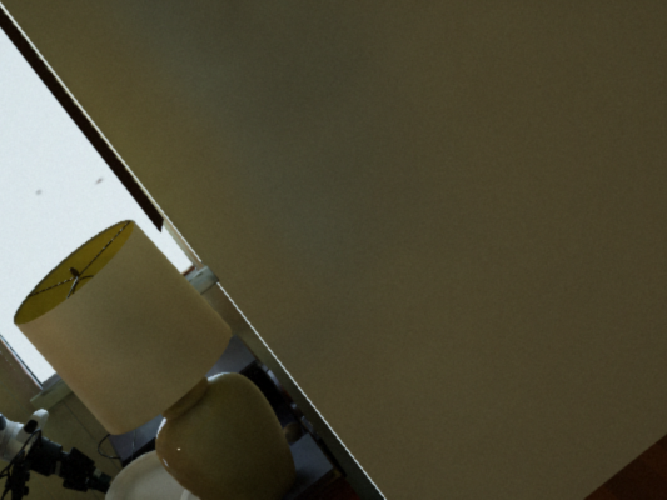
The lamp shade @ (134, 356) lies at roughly 3.6 m from the camera.
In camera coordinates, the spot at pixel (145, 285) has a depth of 3.6 m.
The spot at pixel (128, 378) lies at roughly 3.6 m from the camera.
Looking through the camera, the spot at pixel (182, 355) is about 3.6 m away.
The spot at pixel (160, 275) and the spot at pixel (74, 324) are 0.2 m apart.
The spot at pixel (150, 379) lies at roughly 3.6 m from the camera.
